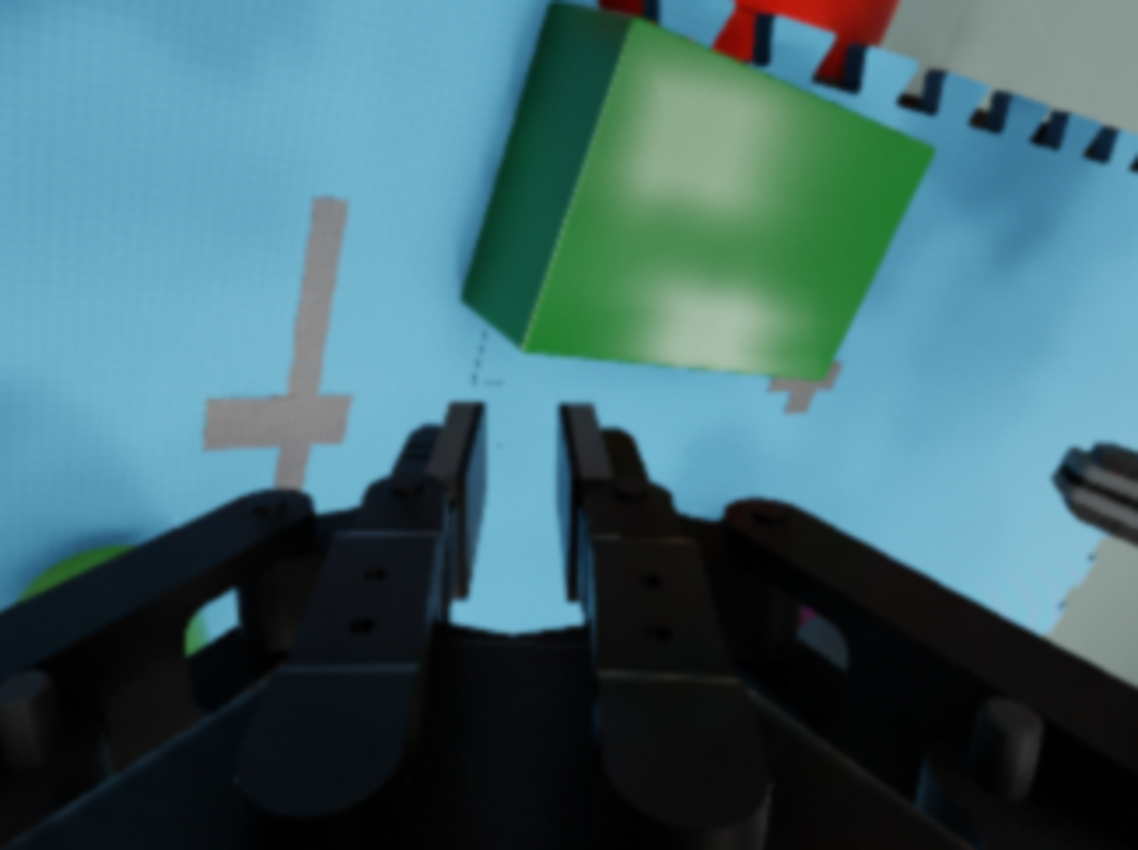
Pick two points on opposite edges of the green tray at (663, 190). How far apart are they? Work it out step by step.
Actual size ≈ 10.3 cm
Edges: (655, 365), (745, 63)
Size in the image = sqrt((745 - 655)^2 + (365 - 63)^2) = 315 px
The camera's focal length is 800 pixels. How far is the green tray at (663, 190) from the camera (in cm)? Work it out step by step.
Depth = focal length * actual size / size in the image = 800 * 10.3 / 315 = 26.2 cm
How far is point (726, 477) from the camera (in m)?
0.41
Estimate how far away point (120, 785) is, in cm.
6.6
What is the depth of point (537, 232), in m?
0.25
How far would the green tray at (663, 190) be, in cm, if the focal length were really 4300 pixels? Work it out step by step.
Depth = focal length * actual size / size in the image = 4300 * 10.3 / 315 = 140.6 cm
